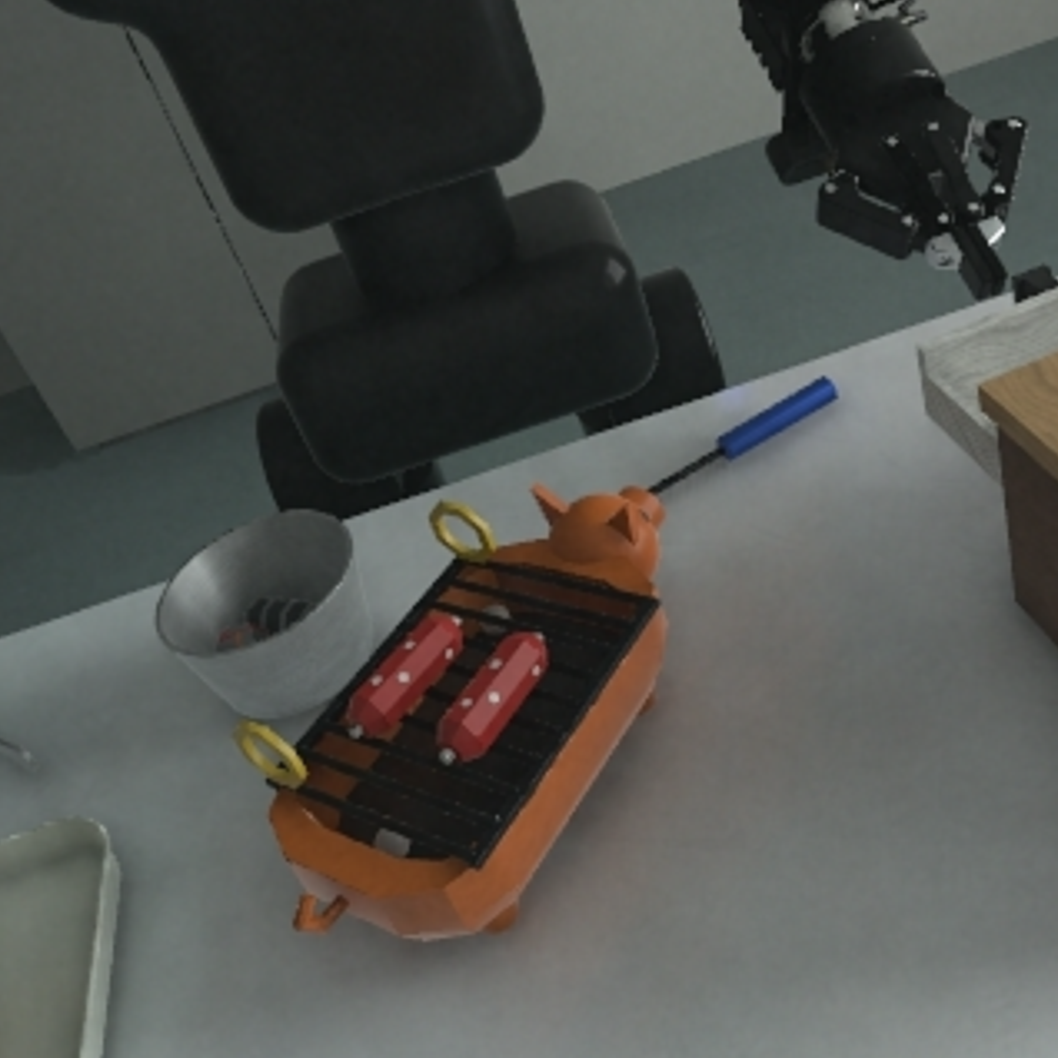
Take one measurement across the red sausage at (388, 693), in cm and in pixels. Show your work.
True size ≈ 7.1 cm
Edges: (349, 735), (458, 619)
Size in pixels = √((458 - 349)² + (735 - 619)²) = 159 px
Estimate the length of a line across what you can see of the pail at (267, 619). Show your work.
True size ≈ 10.5 cm
Edges: (206, 681), (352, 536)
Size in pixels = √((352 - 206)² + (681 - 536)²) = 206 px
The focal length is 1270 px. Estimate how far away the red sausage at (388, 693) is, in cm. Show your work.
Distance from the camera = focal length · true size / size in pixels = 1270 · 7.1 / 159 = 56.7 cm
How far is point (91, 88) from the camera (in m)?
2.125
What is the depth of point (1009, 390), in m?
0.532
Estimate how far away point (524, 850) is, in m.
0.514
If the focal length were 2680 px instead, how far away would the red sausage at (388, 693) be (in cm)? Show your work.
Distance from the camera = focal length · true size / size in pixels = 2680 · 7.1 / 159 = 119.7 cm
